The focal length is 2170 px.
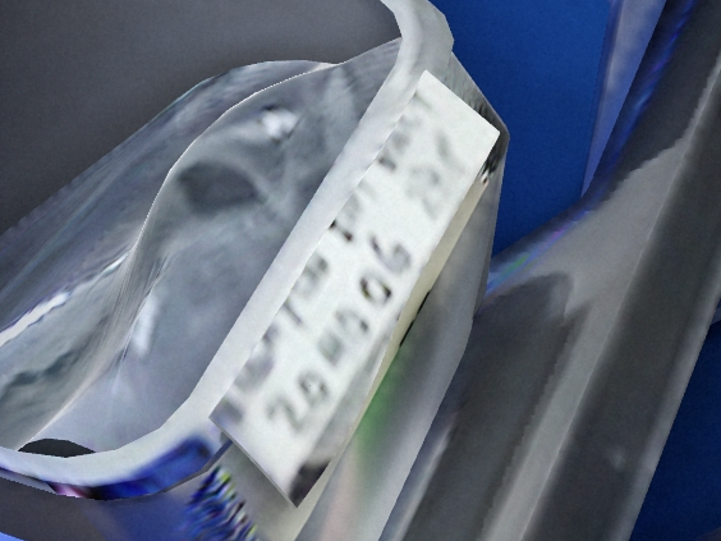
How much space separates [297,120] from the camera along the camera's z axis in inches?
15.73

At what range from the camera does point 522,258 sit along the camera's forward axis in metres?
0.486

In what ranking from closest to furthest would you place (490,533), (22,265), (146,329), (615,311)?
(146,329)
(490,533)
(615,311)
(22,265)

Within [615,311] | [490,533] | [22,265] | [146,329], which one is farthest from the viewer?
[22,265]

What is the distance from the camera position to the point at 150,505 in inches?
13.51

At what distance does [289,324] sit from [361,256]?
0.023m

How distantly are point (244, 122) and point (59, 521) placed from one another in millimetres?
86

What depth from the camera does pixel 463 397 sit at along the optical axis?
0.453 m

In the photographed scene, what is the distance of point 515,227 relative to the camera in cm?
49.2

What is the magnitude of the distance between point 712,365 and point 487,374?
0.146 metres

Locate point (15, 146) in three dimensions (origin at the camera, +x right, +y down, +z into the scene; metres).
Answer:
(-0.078, -0.028, 0.496)

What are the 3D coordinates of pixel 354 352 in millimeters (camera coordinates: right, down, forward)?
(-1, 14, 365)

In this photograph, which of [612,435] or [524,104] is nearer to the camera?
[612,435]

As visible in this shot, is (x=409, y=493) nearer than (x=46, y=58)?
Yes

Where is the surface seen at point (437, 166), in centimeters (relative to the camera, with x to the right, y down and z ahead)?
(1.4, -1.9, 39.5)

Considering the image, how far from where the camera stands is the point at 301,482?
347mm

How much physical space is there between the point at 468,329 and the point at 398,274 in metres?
0.080

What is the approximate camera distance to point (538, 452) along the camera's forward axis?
399 millimetres

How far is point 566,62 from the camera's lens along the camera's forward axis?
0.453m

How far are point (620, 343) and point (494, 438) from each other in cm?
3.1

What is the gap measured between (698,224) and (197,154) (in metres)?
0.113

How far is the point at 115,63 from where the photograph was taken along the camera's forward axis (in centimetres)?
46.6

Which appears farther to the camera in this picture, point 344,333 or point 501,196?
point 501,196
